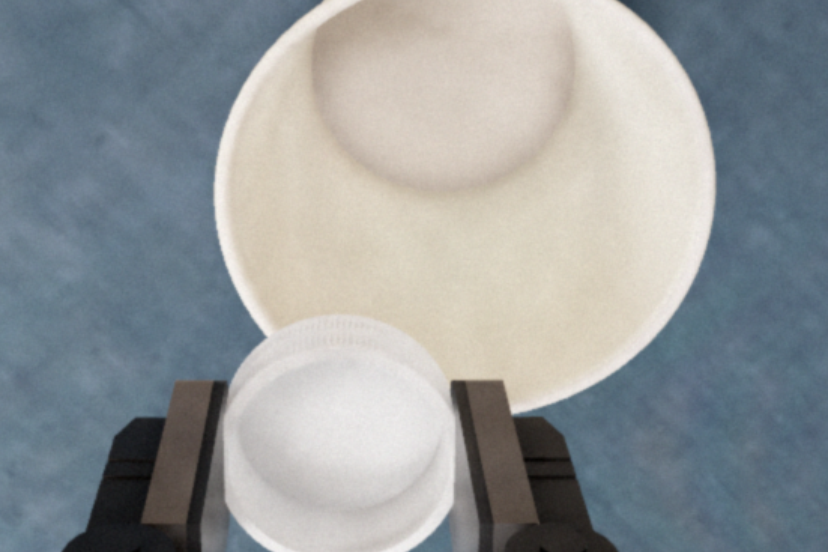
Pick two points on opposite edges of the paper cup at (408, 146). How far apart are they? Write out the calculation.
Real span ≈ 7.4 cm
Edges: (239, 93), (707, 241)
Span in the image = √((707 − 239)² + (241 − 93)²) = 491 px
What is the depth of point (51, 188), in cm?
31.4
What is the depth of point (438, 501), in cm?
19.6
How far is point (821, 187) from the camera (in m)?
0.309
